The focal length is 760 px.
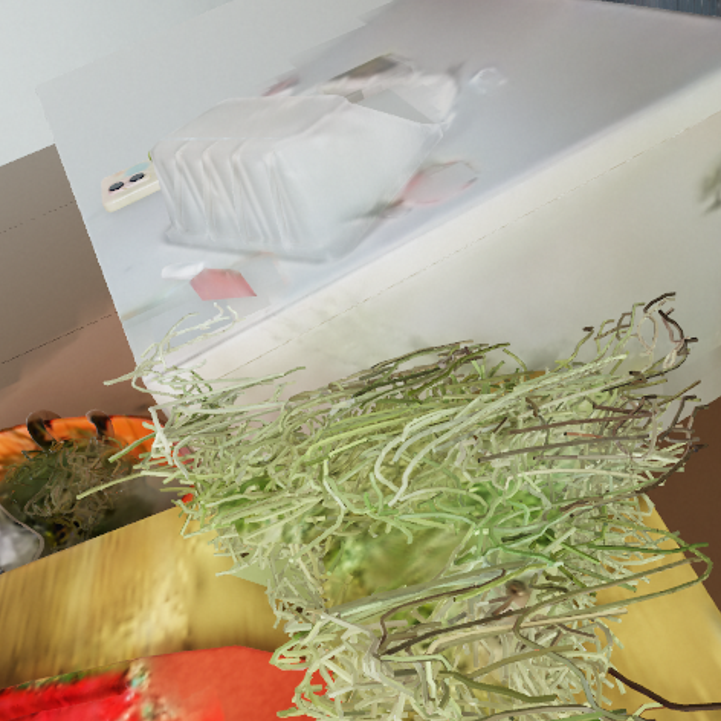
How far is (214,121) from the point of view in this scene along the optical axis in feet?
2.345

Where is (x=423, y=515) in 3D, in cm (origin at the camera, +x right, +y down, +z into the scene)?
(2.3, 5.6, 26.8)

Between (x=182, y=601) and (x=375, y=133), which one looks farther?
(x=375, y=133)

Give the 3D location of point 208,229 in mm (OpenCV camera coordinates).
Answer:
(-133, -114, 712)

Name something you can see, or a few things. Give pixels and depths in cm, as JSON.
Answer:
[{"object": "clear plastic container", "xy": [239, 184], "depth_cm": 65.4}]

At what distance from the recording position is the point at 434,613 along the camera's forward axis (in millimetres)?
249

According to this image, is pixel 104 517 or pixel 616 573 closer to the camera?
pixel 616 573

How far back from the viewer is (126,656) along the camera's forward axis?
405mm

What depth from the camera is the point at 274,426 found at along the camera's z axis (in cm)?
33.3

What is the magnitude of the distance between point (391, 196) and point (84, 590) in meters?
0.409

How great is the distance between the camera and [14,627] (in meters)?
0.452

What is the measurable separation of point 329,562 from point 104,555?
0.244m

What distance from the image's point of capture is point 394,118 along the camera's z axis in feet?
2.310

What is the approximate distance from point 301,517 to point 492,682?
0.106 metres

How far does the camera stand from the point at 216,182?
67.7 centimetres

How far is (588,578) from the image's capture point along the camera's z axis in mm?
326

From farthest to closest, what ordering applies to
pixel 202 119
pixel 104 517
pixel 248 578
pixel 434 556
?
pixel 104 517, pixel 202 119, pixel 248 578, pixel 434 556

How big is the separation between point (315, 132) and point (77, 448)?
46.0 cm
